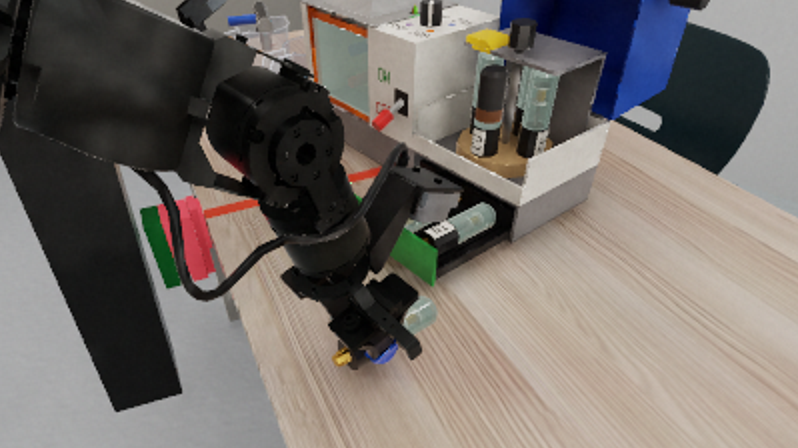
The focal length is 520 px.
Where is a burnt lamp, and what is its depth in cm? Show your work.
Pixel: (489, 79)
Edges: (482, 157), (495, 64)
Apparent span = sqrt((495 - 482)**2 + (157 - 64)**2) = 94 px
Actual span ~ 9.3 cm
Distance = focal length * actual span / apparent span = 520 * 9.3 / 94 = 51.4 cm
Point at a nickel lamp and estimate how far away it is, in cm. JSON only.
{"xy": [463, 227], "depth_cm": 53.9}
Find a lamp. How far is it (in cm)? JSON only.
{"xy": [547, 93], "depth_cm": 52.0}
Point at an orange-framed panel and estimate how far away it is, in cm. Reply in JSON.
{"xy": [349, 51], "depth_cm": 65.8}
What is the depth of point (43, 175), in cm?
49.5
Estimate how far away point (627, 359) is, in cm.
44.9
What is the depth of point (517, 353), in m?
0.458
